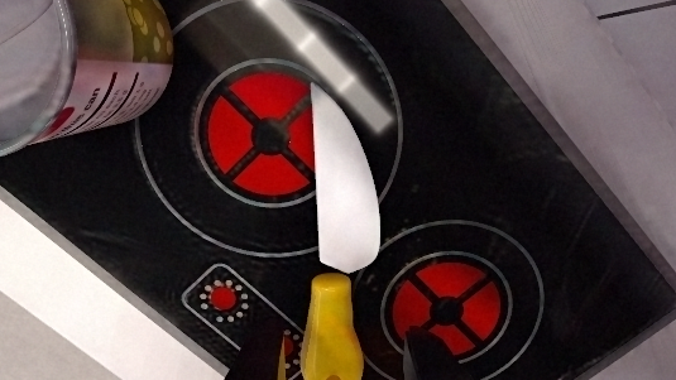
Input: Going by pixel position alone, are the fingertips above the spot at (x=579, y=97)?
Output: No.
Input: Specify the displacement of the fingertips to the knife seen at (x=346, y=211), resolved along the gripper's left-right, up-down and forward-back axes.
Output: Right: 0.1 centimeters, up: 4.4 centimeters and forward: 2.1 centimeters.
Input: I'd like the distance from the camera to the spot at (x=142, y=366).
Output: ~17.0 centimeters.
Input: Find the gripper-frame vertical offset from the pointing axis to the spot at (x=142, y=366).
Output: Down: 4.3 centimeters.
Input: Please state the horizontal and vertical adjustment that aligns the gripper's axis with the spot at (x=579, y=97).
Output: Right: 9.9 centimeters and up: 8.9 centimeters.
